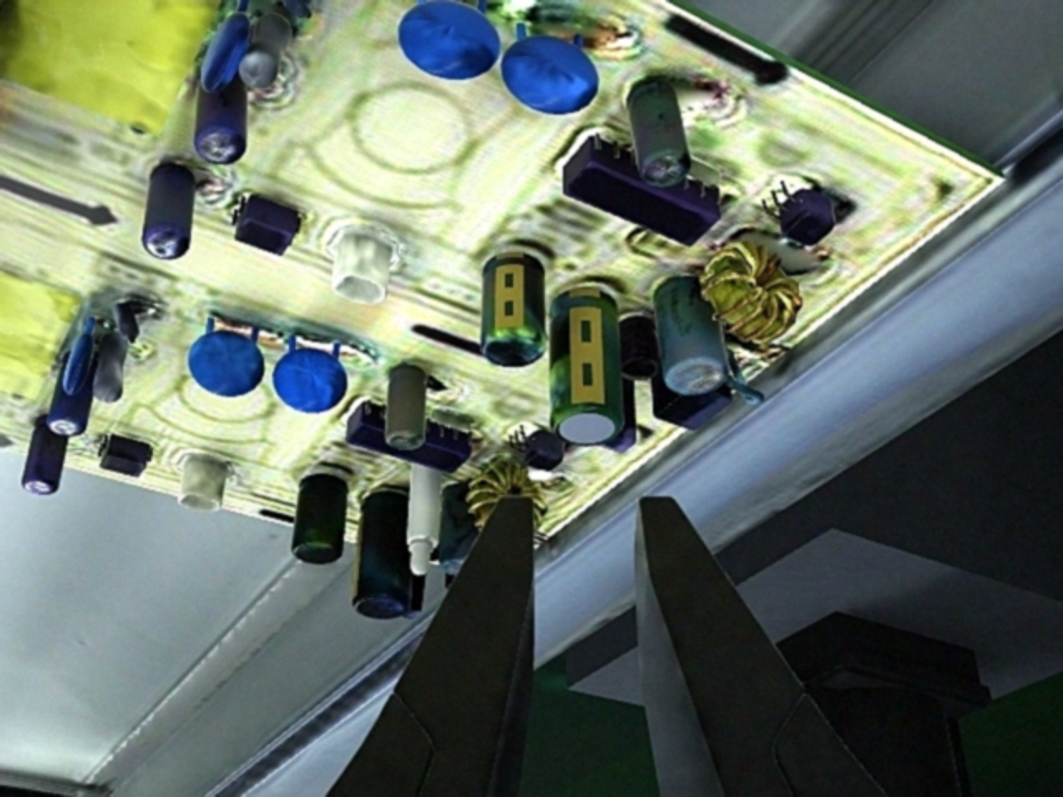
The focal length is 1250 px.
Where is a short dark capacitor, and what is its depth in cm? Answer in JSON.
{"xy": [323, 535], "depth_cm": 20.1}
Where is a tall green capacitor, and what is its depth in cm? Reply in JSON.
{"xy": [593, 404], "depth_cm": 15.7}
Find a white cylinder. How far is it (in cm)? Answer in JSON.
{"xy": [422, 480], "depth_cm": 20.0}
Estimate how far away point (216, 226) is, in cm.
15.9
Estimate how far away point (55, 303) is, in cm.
17.1
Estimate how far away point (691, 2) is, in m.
0.199
